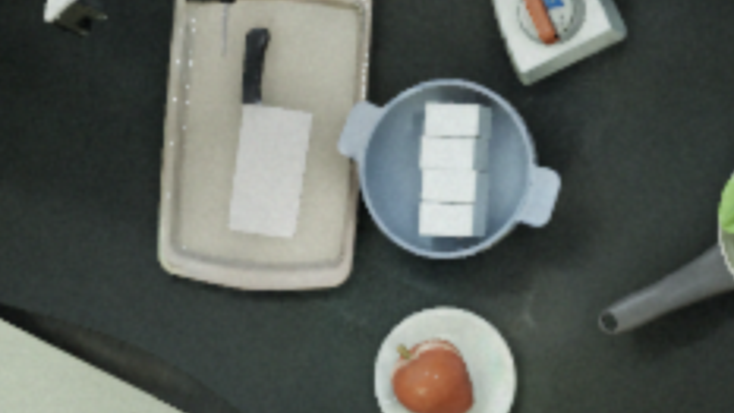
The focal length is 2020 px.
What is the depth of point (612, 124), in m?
1.356
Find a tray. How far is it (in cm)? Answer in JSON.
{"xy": [319, 80], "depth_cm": 143.0}
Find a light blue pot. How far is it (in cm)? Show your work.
Pixel: (392, 124)
Opposite edges: (365, 204), (528, 126)
Span in pixels = √((528 - 365)² + (204 - 126)²) = 181 px
Actual span ≈ 12.2 cm
Depth = focal length · actual span / span in pixels = 2020 · 12.2 / 181 = 136.2 cm
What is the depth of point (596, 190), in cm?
136.2
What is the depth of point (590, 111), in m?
1.361
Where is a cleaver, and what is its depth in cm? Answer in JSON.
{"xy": [281, 159], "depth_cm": 143.8}
